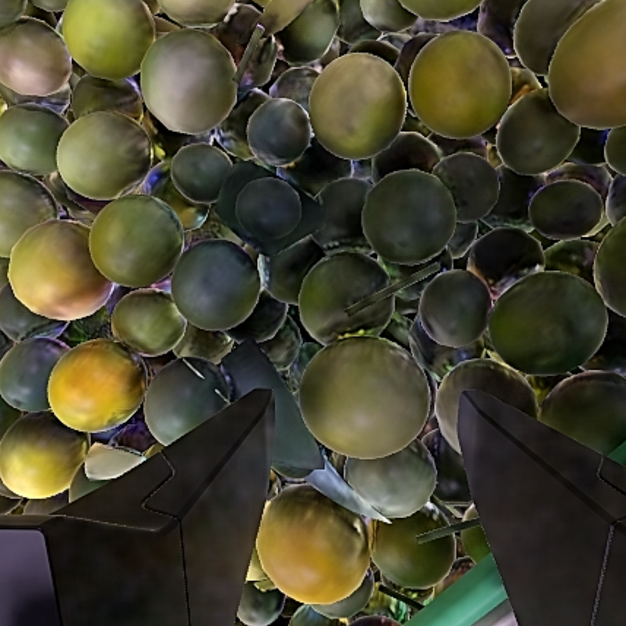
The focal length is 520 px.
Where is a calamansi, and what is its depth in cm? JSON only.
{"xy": [385, 383], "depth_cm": 10.2}
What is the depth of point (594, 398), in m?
0.103
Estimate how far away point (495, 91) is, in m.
0.109
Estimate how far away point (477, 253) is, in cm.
12.3
